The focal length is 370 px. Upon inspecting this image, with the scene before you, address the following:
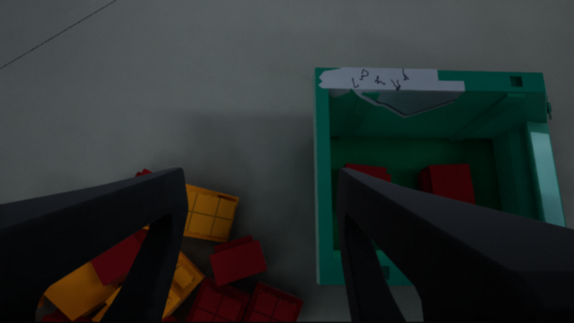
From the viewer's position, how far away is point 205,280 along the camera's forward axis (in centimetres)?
23.5

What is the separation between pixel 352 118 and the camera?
0.243m

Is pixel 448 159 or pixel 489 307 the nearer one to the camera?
pixel 489 307

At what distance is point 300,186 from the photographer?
0.272 m

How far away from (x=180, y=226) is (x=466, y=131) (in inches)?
9.11

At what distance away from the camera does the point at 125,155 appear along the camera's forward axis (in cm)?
27.1

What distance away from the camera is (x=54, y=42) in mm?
288

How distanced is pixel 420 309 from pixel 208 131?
7.82 inches

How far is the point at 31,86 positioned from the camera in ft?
0.916

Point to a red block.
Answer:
(251,256)

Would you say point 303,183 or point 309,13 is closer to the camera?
point 303,183

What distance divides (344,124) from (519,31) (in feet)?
0.608

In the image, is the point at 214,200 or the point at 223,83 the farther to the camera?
the point at 223,83

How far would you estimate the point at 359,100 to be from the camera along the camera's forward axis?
8.57 inches

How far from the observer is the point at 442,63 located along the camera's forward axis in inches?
11.87

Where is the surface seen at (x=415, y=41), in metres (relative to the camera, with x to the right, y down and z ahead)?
(0.107, -0.099, 0.305)

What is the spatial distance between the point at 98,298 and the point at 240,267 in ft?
0.308

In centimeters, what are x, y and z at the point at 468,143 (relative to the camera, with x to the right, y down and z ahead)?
(14.0, -1.3, 28.3)
